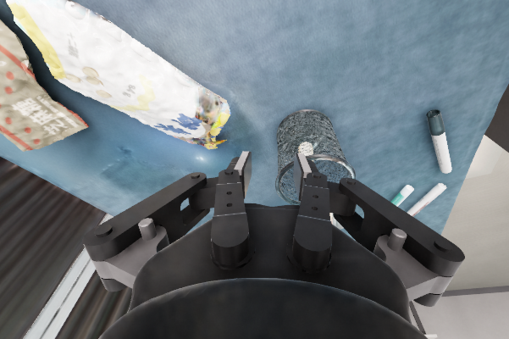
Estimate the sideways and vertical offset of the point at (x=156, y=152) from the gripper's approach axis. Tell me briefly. It's 19 centimeters to the left and 5 centimeters down.
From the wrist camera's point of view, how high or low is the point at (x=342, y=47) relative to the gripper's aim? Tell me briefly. A correction of 9 centimeters up.
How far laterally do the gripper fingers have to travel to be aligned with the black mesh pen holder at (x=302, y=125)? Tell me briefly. Something like 4 centimeters to the right.
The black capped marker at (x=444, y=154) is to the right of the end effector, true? Yes.
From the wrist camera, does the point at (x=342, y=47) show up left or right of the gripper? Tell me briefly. My answer: right.
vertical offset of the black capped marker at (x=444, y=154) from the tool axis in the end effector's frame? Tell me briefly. Move 4 centimeters down.
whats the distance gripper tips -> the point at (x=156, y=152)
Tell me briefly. About 25 centimeters.
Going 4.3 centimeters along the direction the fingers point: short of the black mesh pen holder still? Yes.
